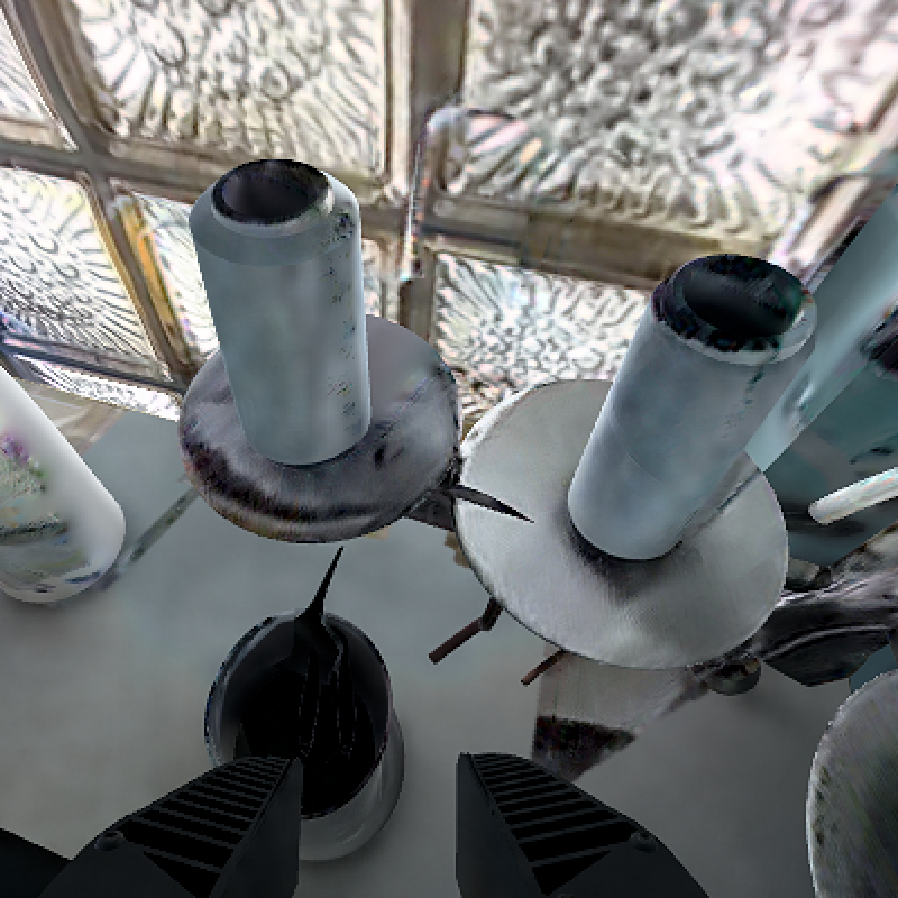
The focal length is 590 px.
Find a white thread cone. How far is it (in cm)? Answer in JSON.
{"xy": [656, 438], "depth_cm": 15.6}
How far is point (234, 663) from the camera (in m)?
0.230
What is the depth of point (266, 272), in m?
0.160
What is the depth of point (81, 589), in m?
0.330
